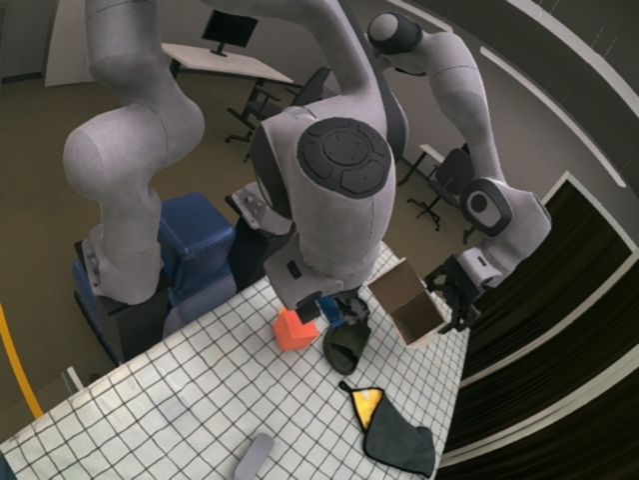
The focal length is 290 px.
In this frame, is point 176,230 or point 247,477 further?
point 176,230

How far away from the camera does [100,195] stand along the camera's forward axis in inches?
10.76

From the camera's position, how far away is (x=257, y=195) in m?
0.85

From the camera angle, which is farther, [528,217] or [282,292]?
[528,217]

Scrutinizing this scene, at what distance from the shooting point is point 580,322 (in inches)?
29.99

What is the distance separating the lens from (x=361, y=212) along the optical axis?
0.654 ft

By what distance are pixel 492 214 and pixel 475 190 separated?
0.172 ft

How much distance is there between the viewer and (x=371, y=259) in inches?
11.24

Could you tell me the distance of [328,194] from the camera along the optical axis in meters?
0.19

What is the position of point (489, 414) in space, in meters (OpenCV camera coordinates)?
(0.641, 0.656, 0.815)

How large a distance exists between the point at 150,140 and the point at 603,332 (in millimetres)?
1243

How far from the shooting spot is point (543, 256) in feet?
3.32

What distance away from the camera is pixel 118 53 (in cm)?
24.0

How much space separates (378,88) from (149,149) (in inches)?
11.22

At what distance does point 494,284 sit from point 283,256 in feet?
1.32

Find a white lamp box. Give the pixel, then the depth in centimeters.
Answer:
(410,294), 57.1 centimeters

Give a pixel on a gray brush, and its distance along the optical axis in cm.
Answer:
[264,448], 41.5 cm

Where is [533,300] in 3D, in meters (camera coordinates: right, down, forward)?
(0.951, 0.268, 1.016)
